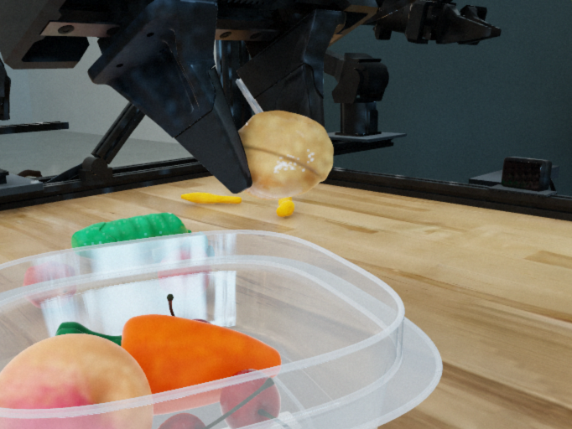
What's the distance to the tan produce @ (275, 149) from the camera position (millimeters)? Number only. 237
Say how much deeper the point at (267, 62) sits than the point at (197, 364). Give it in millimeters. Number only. 63
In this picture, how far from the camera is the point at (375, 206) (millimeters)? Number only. 633
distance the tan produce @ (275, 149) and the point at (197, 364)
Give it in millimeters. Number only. 91
